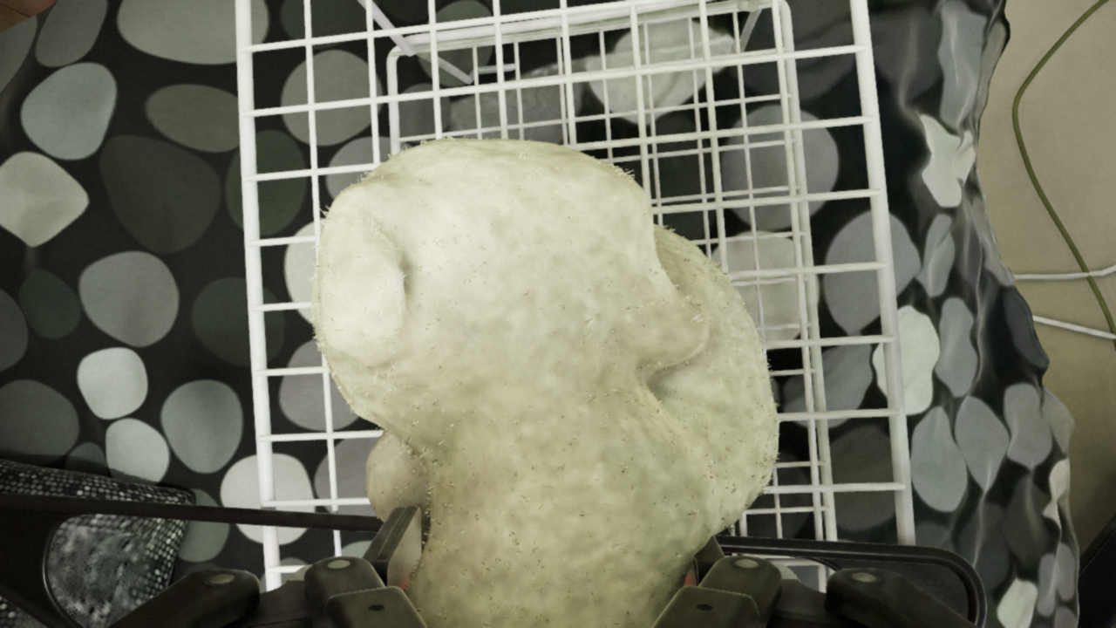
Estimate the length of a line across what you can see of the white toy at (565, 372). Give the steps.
Real span ≈ 9.2 cm
Opposite edges: (377, 440), (745, 308)
Span in the image = √((745 - 377)² + (440 - 308)²) = 391 px
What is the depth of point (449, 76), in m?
0.736
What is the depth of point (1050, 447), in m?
0.809
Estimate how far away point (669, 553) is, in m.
0.159
